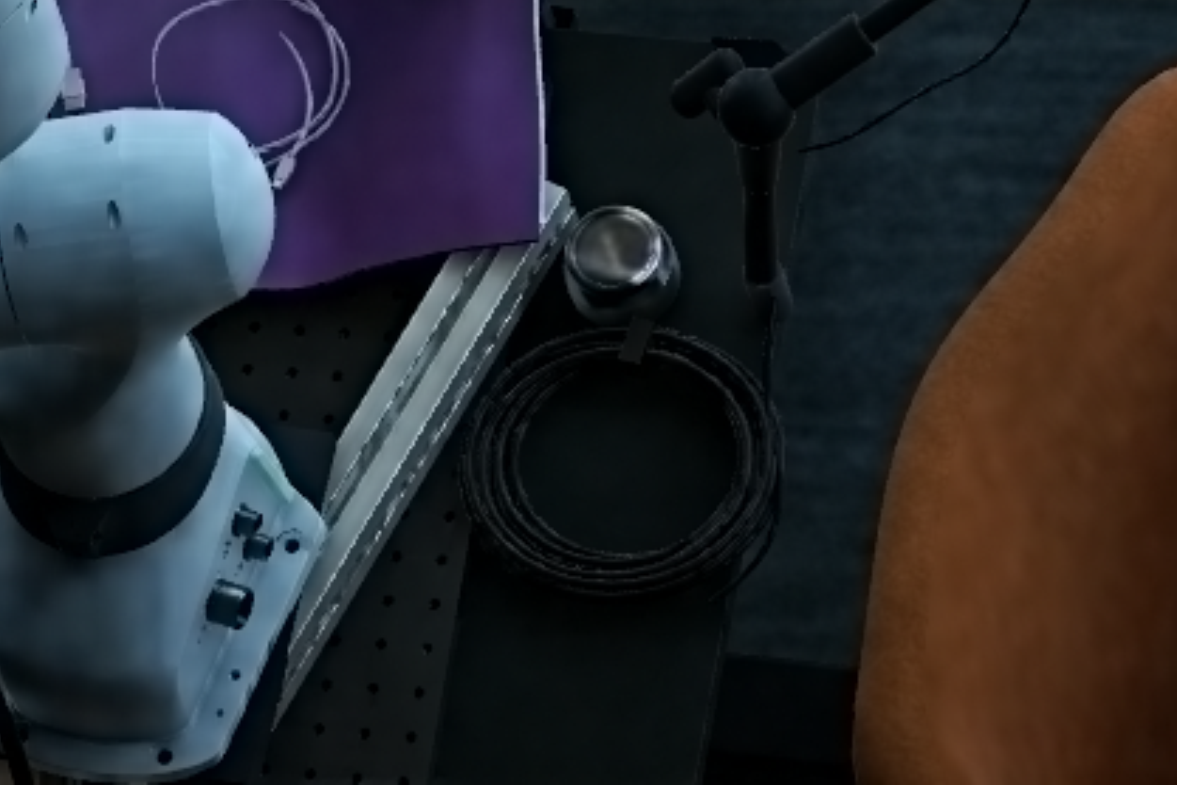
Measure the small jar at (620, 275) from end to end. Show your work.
Actual size ≈ 6.4 cm
Endpoints: (620, 206), (620, 324)
Size in pixels = 324 − 206 = 118 px
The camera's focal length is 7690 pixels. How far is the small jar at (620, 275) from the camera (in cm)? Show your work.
Distance from the camera = focal length × actual size / size in pixels = 7690 × 6.4 / 118 = 417.1 cm
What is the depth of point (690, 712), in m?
4.05
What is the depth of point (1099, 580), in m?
4.14
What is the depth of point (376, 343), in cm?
418.6
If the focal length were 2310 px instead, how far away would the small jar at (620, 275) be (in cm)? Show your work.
Distance from the camera = focal length × actual size / size in pixels = 2310 × 6.4 / 118 = 125.3 cm
